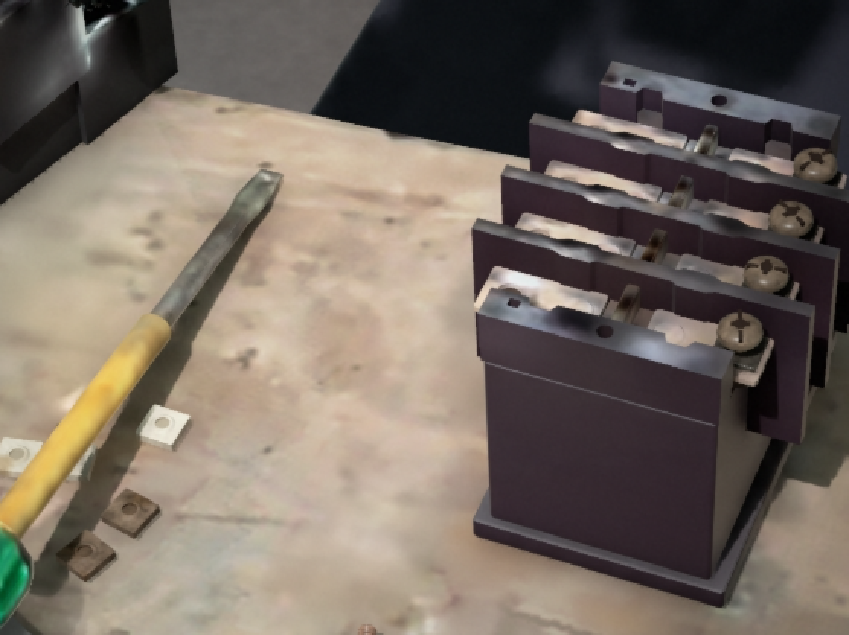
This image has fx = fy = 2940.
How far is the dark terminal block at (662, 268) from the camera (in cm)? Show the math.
Actual size ≈ 10.4 cm
Edge pixels: (575, 566), (716, 87)
Apparent size = √((716 − 575)² + (566 − 87)²) = 499 px
Depth = focal length × actual size ÷ apparent size = 2940 × 10.4 ÷ 499 = 61.3 cm
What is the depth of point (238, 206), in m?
0.688
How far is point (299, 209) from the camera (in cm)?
69.7
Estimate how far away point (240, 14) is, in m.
1.769
